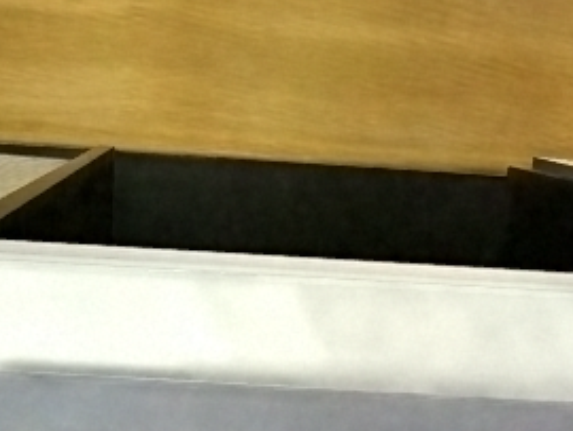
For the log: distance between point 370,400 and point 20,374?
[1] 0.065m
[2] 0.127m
[1]
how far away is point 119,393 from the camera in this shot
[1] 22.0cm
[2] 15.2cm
[2]
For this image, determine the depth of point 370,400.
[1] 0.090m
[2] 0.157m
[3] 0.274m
[2]
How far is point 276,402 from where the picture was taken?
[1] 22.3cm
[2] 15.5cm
[2]
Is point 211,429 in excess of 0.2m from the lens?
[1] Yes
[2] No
[2]
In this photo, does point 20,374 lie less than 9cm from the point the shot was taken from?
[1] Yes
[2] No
[2]
